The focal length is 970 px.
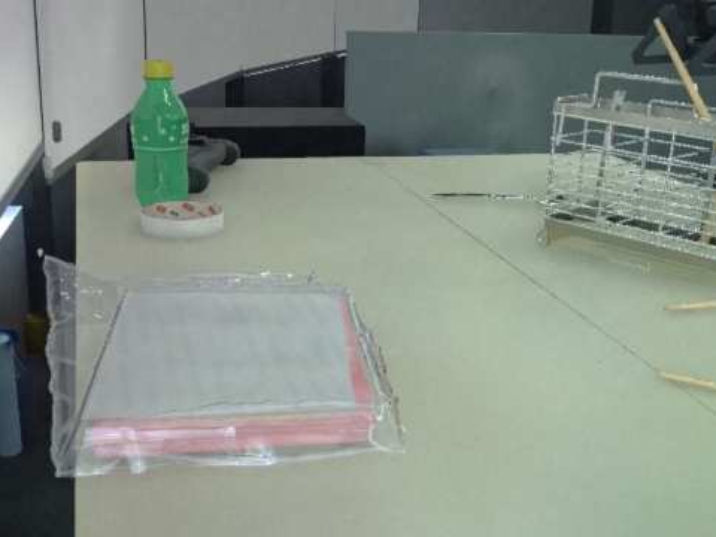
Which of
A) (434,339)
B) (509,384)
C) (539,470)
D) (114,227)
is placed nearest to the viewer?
(539,470)

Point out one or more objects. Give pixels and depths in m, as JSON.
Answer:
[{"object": "wire basket", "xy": [603, 236], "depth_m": 0.927}, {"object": "plastic package", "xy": [123, 402], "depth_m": 0.556}, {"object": "green bottle", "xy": [161, 151], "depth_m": 1.056}]

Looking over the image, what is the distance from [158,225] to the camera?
38.69 inches

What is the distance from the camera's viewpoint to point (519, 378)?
674 millimetres

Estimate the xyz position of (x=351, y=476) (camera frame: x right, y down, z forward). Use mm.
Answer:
(-4, 115, 538)

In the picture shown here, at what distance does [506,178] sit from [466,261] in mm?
409

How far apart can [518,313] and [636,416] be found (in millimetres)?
194

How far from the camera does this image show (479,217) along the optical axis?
3.630 feet

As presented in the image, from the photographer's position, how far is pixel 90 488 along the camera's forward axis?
0.519 metres

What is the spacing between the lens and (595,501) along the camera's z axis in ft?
1.704

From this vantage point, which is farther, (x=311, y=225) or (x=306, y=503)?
(x=311, y=225)

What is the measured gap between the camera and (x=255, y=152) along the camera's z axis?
9.496 feet

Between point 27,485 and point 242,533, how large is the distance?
1.664 metres

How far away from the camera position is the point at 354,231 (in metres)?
1.027

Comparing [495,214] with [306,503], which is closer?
[306,503]

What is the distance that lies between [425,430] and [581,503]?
11.2cm

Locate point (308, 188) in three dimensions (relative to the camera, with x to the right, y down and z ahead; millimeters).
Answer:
(-62, -100, 1216)

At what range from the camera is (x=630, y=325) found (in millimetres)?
780
